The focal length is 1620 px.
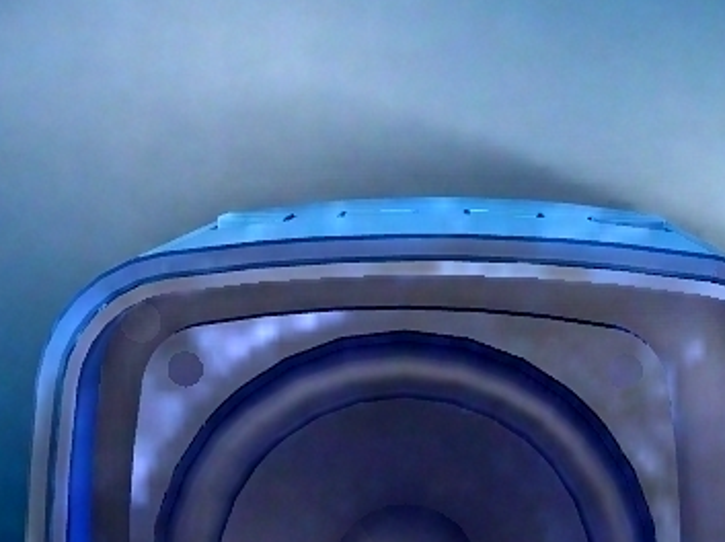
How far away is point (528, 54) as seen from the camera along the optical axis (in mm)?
202

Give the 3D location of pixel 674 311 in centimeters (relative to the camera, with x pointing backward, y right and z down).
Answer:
(-15.0, 2.9, 0.4)

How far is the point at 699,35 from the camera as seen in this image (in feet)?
0.658

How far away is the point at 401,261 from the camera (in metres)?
0.142

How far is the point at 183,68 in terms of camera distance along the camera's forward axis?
20.5cm

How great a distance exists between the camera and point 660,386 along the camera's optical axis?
0.148 m

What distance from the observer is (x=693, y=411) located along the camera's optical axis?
0.151 metres

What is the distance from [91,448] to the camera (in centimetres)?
15.4

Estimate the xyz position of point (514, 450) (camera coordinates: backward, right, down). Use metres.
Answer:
(-0.150, 0.014, 0.017)

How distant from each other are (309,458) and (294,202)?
0.198ft

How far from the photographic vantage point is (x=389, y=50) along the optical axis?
0.666 feet

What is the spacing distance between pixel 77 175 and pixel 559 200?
61 millimetres

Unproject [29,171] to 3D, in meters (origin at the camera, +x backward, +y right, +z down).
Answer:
(-0.207, -0.042, -0.012)

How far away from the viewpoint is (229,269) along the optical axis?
0.467ft

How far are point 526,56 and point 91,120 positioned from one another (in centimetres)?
5.5
